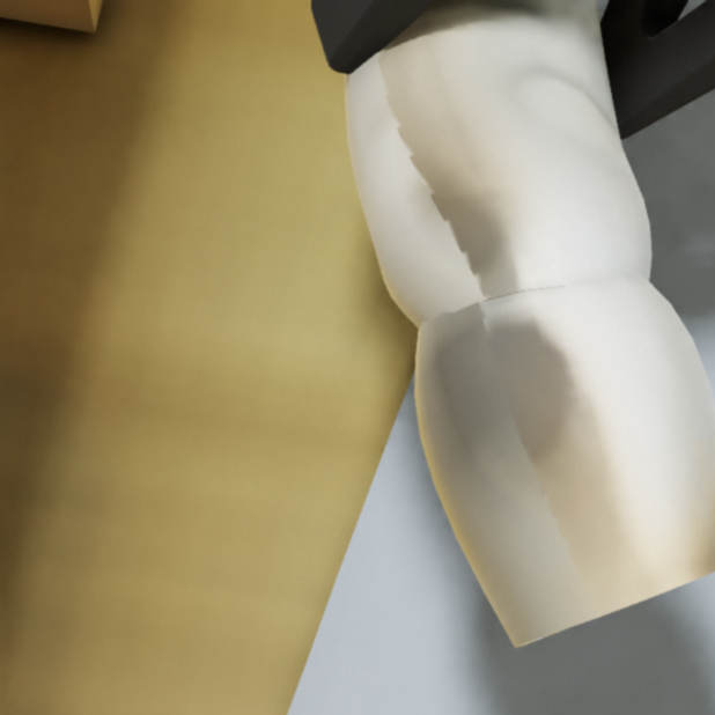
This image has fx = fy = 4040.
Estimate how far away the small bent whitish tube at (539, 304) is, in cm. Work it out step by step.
Real size ≈ 3.1 cm
Opposite edges: (417, 341), (650, 272)
Apparent size = sqrt((650 - 417)^2 + (341 - 272)^2) = 243 px
Depth = focal length * real size / apparent size = 4040 * 3.1 / 243 = 51.5 cm
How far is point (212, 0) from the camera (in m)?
0.684
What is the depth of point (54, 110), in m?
0.672
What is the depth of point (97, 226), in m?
0.662
